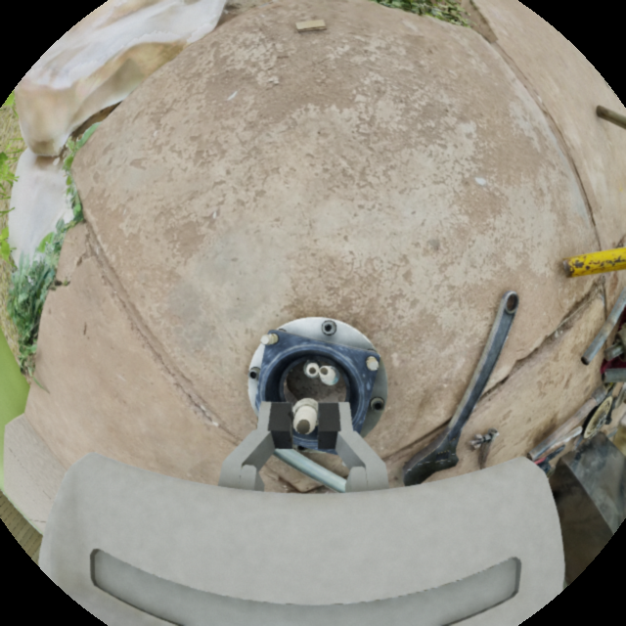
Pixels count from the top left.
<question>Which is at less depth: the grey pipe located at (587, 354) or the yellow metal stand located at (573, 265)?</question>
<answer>The yellow metal stand.</answer>
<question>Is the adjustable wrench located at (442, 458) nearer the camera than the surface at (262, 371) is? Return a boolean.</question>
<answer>False</answer>
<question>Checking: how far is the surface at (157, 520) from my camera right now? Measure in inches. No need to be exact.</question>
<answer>Approx. 2 in.</answer>
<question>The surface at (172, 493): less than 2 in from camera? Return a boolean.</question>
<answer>False</answer>
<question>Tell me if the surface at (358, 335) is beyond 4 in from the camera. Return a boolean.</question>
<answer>True</answer>
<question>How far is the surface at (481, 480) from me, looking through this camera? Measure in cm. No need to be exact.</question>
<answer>Approx. 7 cm.</answer>
